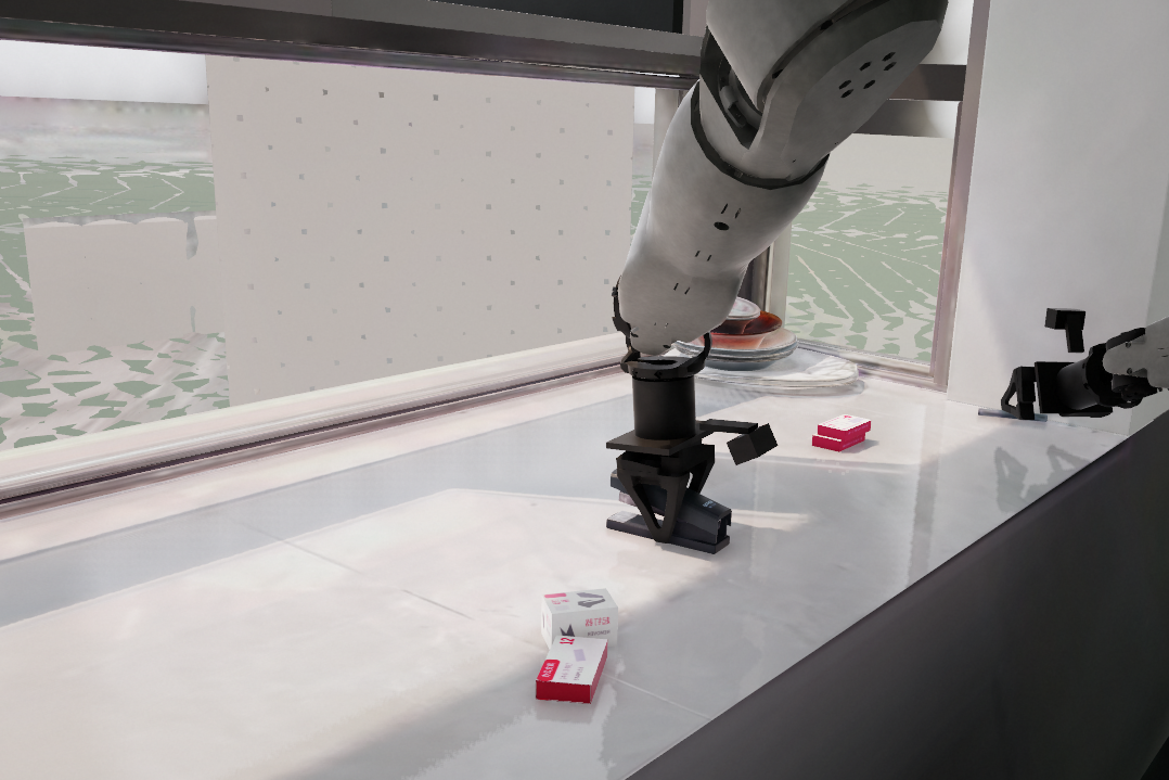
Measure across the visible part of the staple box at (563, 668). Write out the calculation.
Physical size ≈ 4.2 cm
Endpoints: (542, 666), (601, 672)
Size in pixels = √((601 − 542)² + (672 − 666)²) = 59 px
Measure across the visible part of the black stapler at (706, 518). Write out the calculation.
Physical size ≈ 4.8 cm
Endpoints: (696, 549), (713, 500)
Size in pixels = √((713 − 696)² + (549 − 500)²) = 52 px
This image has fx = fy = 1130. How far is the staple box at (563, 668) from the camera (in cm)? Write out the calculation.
Distance = focal length × physical size / size in pixels = 1130 × 4.2 / 59 = 80.4 cm
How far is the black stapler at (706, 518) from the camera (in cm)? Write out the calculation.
Distance = focal length × physical size / size in pixels = 1130 × 4.8 / 52 = 104.3 cm
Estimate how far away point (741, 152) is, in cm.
66.7
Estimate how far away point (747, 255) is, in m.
0.795
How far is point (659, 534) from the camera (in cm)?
104.2
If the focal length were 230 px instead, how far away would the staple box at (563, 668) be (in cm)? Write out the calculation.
Distance = focal length × physical size / size in pixels = 230 × 4.2 / 59 = 16.4 cm
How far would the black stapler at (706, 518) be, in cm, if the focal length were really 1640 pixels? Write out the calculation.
Distance = focal length × physical size / size in pixels = 1640 × 4.8 / 52 = 151.4 cm
